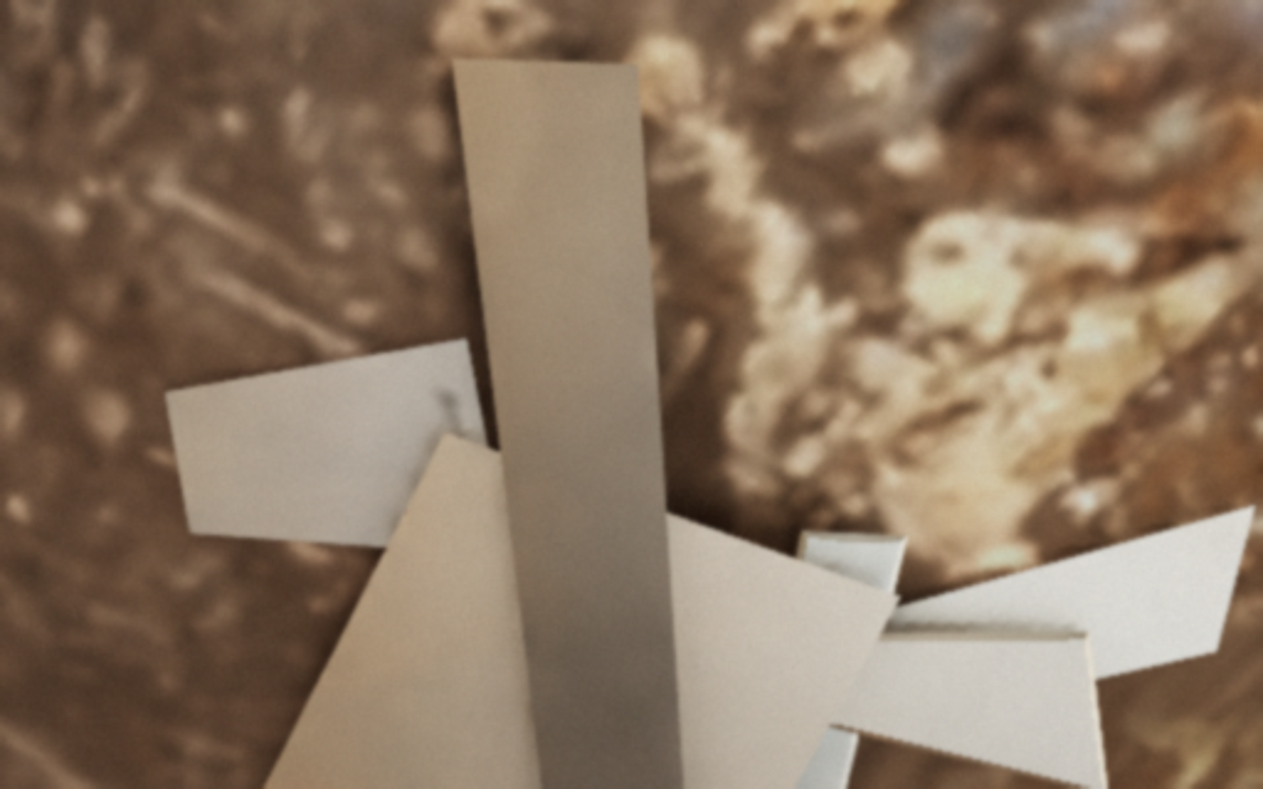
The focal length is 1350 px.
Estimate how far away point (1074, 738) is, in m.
0.228
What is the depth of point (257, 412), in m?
0.199
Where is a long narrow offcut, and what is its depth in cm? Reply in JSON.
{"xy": [595, 454], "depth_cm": 19.8}
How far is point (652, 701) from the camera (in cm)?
21.3
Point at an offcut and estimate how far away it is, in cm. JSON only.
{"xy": [995, 713], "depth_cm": 22.4}
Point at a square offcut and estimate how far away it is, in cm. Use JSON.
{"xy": [378, 711], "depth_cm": 21.8}
